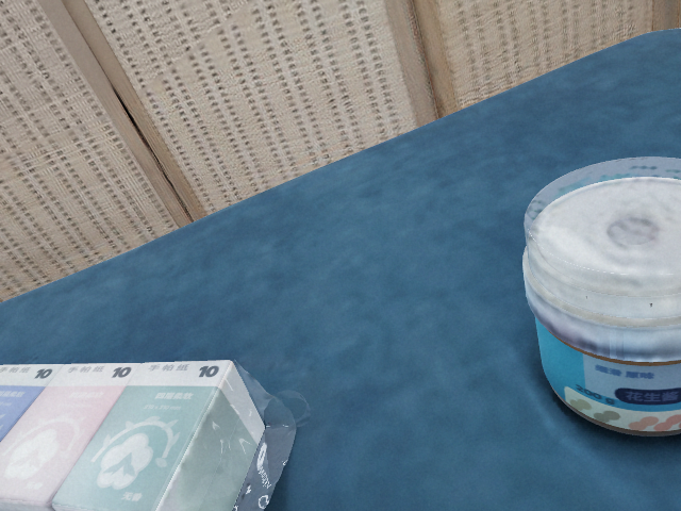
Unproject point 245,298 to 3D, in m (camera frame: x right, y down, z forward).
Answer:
(-0.065, 0.029, 0.351)

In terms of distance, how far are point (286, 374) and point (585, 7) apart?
869mm

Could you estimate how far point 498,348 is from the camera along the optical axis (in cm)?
24.9

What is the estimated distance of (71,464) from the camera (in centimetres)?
21.3

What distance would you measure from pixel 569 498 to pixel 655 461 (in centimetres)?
3.4

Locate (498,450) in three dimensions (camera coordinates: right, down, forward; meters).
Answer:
(0.064, 0.078, 0.208)

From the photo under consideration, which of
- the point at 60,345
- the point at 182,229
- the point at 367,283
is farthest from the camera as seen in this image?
the point at 182,229

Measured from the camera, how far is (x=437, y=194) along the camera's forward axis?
0.378m

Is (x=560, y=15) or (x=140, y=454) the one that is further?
(x=560, y=15)

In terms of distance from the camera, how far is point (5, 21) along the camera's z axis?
0.790 m

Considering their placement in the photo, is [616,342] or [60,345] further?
[60,345]

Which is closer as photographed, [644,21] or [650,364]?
[650,364]

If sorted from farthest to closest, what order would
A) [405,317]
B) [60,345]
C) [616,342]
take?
[60,345] → [405,317] → [616,342]

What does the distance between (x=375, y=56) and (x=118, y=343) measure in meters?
0.573

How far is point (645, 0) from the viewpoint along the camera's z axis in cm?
92.2

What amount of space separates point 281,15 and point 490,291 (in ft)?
2.014

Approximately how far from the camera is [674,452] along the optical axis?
0.186 metres

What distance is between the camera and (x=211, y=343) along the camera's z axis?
324 mm

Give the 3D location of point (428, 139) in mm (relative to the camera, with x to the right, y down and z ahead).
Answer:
(77, -102, 457)

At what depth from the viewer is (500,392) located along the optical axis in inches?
9.03

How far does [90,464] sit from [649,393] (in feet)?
0.691

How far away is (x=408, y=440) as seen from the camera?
0.225 metres

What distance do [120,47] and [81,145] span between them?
19.6 centimetres
